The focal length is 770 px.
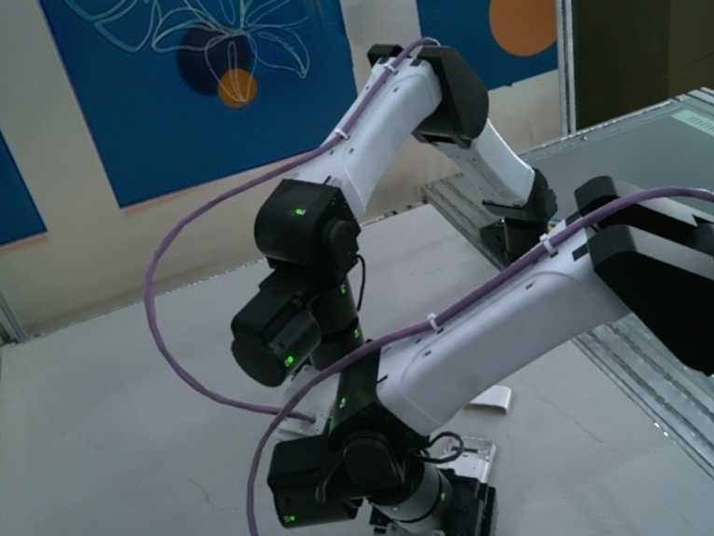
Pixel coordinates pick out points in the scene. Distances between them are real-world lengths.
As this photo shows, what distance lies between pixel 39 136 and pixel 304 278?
640 mm

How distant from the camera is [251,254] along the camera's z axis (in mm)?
1338

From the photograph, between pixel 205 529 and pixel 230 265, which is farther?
pixel 230 265

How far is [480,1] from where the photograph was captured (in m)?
1.258

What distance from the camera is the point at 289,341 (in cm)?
66.4

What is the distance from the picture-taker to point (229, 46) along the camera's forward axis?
3.806 ft

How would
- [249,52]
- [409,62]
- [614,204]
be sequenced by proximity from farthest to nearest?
[249,52] → [409,62] → [614,204]

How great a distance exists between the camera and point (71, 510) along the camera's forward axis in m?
0.888

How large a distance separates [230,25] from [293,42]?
100 millimetres

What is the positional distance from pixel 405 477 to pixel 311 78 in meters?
0.796

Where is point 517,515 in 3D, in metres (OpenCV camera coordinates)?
(0.161, 0.247, 0.760)

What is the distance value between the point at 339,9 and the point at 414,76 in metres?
0.498

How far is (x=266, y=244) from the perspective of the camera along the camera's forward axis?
683 mm

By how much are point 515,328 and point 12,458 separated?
75.3 cm

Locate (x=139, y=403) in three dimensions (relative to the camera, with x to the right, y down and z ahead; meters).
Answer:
(-0.285, 0.178, 1.022)

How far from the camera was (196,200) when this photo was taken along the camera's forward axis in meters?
1.259

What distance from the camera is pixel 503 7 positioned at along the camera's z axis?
127.7 cm

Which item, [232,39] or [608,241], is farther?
[232,39]

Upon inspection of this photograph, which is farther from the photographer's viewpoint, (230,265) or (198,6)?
(230,265)

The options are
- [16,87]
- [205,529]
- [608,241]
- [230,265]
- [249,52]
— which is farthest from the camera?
[230,265]

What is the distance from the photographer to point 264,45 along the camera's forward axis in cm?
117.6

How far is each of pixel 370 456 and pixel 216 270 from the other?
841 mm

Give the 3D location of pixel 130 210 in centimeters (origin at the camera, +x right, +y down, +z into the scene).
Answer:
(-35.7, -9.0, 123.0)
